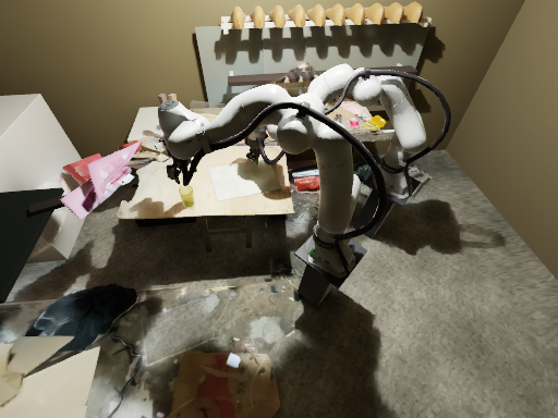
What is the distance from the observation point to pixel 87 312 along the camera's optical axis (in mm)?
1432

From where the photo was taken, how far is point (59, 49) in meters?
1.605

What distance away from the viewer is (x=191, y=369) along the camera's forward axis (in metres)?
1.353

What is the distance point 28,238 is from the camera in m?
1.058

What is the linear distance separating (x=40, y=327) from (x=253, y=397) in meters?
1.084

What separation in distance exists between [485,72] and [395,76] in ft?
4.649

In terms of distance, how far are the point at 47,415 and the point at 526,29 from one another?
310.1cm

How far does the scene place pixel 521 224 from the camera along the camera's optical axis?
1.879 metres

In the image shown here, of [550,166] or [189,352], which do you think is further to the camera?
[550,166]

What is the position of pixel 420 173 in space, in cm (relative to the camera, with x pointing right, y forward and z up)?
(110.0, 222.4, 27.6)

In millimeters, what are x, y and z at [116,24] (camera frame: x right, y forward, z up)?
(-886, 1552, 1005)

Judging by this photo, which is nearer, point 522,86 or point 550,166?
point 550,166

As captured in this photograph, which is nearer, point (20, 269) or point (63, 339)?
point (20, 269)

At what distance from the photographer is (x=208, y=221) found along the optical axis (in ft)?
6.442

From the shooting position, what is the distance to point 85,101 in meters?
1.834

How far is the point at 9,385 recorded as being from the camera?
44.78 inches

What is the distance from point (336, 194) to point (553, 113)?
5.364 ft
